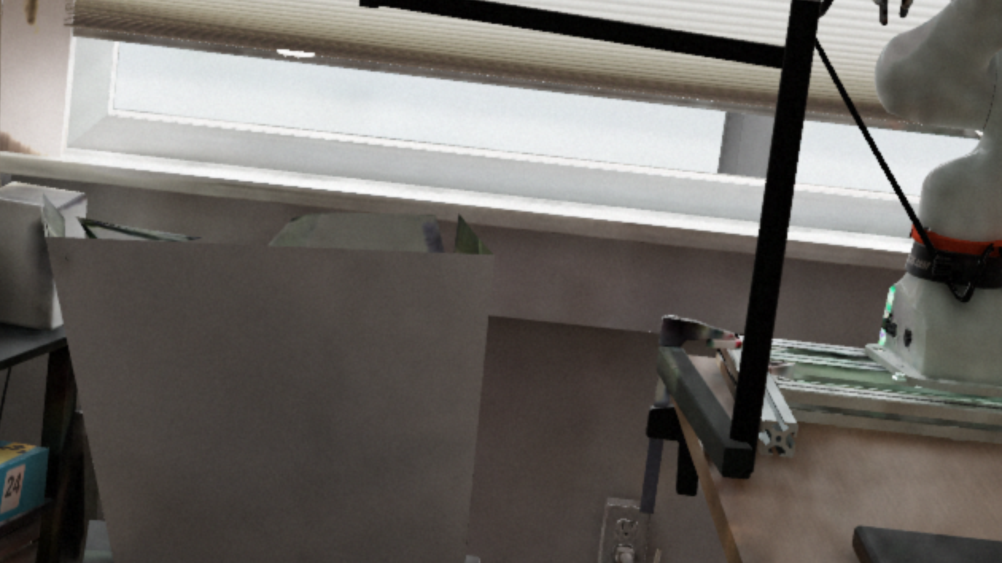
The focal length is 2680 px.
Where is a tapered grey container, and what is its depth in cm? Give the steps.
Location: (357, 342)
Opposite edges: (84, 420), (476, 438)
Size in pixels = √((476 - 84)² + (438 - 420)²) = 392 px
True size ≈ 41.6 cm
Depth = focal length · true size / size in pixels = 2680 · 41.6 / 392 = 284.4 cm
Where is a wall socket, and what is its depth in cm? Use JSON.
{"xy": [624, 514], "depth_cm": 399.3}
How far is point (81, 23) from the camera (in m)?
3.758
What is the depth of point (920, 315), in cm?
307.5
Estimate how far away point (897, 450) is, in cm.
293.8
